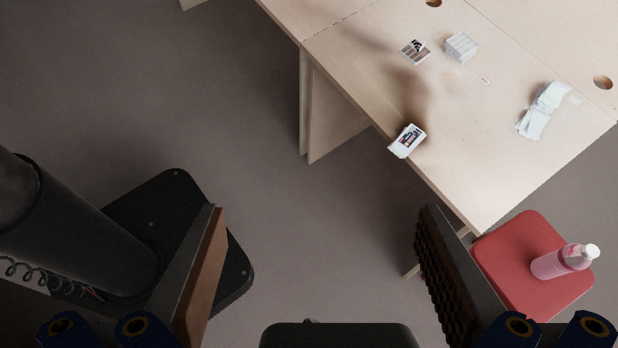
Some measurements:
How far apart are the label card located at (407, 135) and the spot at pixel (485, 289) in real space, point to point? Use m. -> roughly 0.882 m
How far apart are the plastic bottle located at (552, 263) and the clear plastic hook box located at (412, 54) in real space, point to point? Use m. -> roughly 0.682 m
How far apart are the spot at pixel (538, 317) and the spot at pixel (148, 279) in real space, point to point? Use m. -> roughly 1.116 m
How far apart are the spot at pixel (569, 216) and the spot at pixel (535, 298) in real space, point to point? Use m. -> roughly 0.787 m
